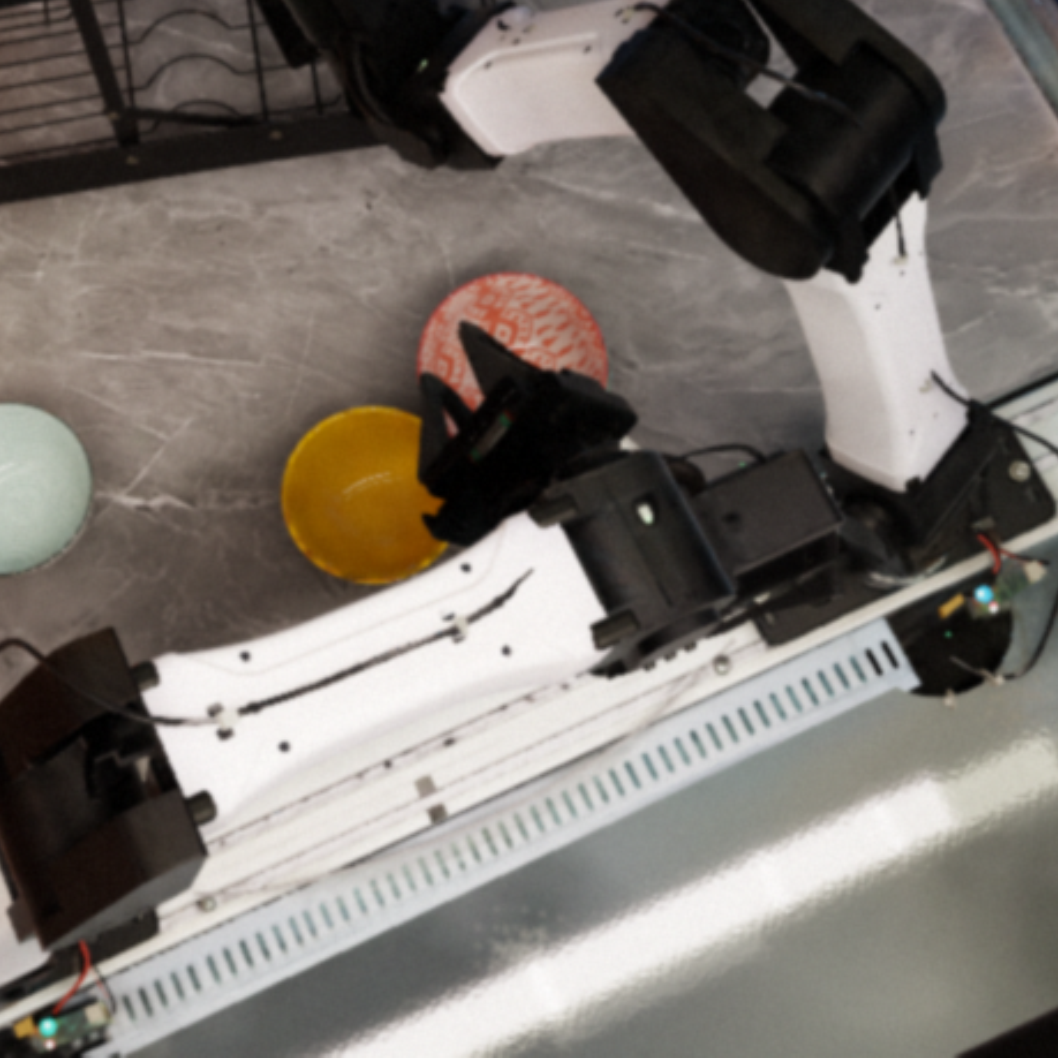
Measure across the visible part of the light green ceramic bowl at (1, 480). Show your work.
Actual span ≈ 11.1 cm
Opposite edges: (4, 401), (4, 576)
Apparent span = 576 − 401 = 175 px
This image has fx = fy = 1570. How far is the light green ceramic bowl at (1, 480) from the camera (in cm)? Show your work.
Distance = focal length × actual span / apparent span = 1570 × 11.1 / 175 = 99.6 cm
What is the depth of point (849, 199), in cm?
64.9
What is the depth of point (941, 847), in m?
0.940
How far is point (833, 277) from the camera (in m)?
0.691
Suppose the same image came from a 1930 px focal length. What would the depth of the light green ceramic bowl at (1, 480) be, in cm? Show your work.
Distance = focal length × actual span / apparent span = 1930 × 11.1 / 175 = 122.4 cm
